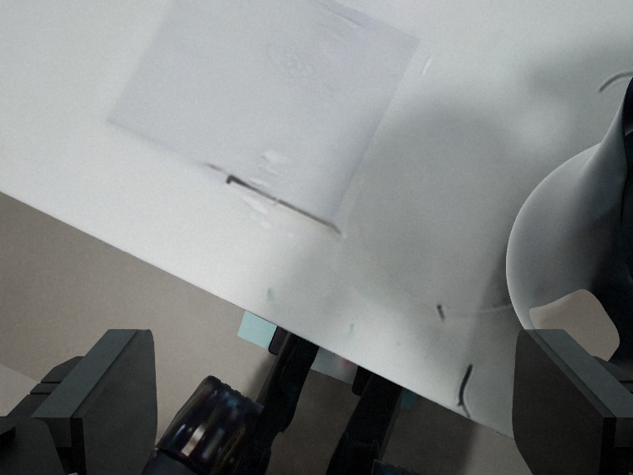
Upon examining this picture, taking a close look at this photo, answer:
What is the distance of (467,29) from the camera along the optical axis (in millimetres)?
510

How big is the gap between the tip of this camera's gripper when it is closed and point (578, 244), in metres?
0.23

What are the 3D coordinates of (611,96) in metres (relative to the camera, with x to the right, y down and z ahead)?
(0.213, -0.102, 0.509)

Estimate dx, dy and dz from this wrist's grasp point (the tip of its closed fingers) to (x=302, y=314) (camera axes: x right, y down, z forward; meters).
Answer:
(-0.014, 0.029, 0.378)

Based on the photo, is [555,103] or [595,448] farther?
[555,103]

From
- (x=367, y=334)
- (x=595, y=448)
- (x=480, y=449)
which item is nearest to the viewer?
(x=595, y=448)

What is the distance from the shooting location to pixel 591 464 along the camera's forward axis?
9.2 centimetres

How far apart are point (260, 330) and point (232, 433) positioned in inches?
20.13

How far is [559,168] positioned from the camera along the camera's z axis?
1.419 feet

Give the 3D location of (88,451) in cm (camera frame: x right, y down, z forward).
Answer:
(-2.9, 2.7, 9.0)

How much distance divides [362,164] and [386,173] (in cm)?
1.8

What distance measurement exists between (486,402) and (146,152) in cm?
30.1

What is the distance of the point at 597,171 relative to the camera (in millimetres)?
317

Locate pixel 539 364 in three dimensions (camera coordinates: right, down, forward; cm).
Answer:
(3.6, 2.0, 11.3)

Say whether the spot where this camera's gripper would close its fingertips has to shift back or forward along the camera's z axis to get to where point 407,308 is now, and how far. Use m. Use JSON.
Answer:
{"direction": "forward", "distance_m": 0.378}

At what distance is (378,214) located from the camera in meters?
0.51

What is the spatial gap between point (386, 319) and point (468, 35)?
213 millimetres

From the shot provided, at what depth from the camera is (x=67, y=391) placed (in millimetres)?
96

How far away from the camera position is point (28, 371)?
4.111 ft

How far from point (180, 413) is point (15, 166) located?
1.030 feet

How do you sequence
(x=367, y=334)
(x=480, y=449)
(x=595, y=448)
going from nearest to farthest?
(x=595, y=448) → (x=367, y=334) → (x=480, y=449)

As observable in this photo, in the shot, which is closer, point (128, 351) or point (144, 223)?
point (128, 351)

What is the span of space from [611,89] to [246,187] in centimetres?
27.2

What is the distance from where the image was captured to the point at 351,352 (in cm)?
50.3

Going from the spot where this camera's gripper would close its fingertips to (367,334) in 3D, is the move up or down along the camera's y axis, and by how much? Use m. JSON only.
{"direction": "down", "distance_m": 0.043}

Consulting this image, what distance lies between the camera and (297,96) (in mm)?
509
